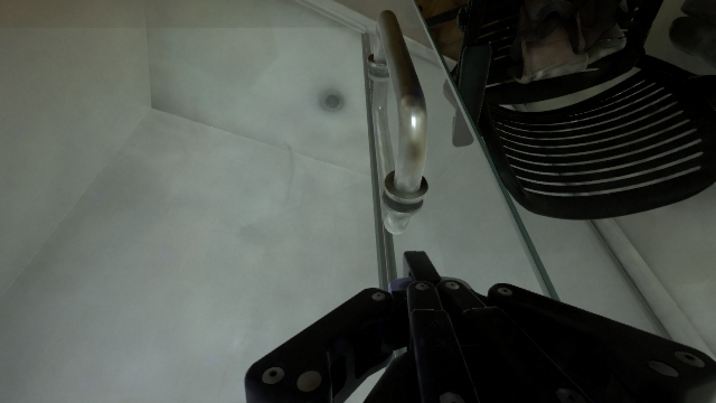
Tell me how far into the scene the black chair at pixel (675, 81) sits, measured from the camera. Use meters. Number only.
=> 0.674
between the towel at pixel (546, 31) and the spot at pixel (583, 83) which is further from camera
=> spot at pixel (583, 83)
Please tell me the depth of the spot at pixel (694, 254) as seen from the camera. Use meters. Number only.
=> 0.711
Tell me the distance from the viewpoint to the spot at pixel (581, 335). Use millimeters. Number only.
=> 94
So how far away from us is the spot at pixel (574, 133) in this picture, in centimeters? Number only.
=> 74.0
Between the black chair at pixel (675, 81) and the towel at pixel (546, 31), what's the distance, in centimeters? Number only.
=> 31.4
